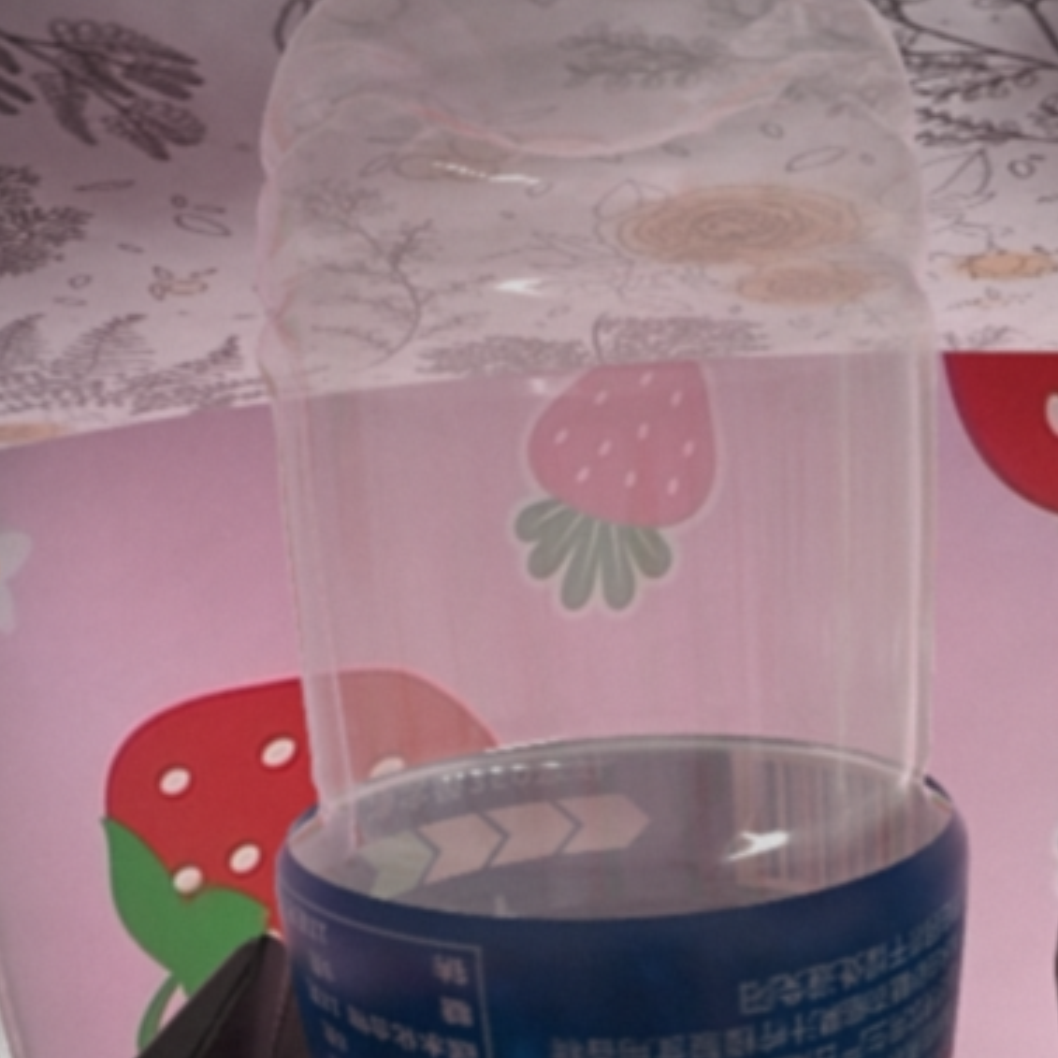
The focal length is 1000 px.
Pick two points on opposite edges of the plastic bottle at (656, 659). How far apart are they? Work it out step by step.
Real span ≈ 5.2 cm
Edges: (300, 672), (934, 649)
Apparent span = √((934 - 300)² + (672 - 649)²) = 634 px
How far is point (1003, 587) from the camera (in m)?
0.33
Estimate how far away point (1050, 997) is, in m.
0.34
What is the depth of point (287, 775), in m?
0.36
